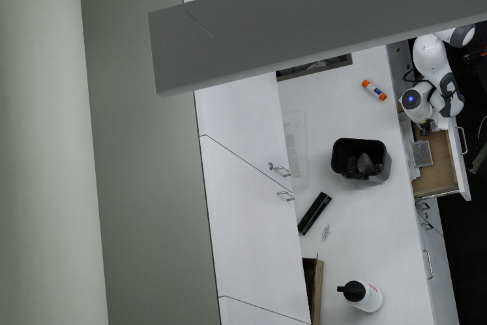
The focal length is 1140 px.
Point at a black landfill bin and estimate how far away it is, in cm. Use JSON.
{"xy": [379, 153], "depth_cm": 412.9}
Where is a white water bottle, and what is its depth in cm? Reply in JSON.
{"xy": [369, 301], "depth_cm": 383.9}
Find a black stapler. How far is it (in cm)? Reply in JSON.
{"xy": [314, 214], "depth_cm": 411.3}
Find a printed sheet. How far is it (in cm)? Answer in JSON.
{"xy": [302, 132], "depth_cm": 424.9}
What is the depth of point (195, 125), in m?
3.02
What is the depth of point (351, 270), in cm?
406.0
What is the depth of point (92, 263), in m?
2.92
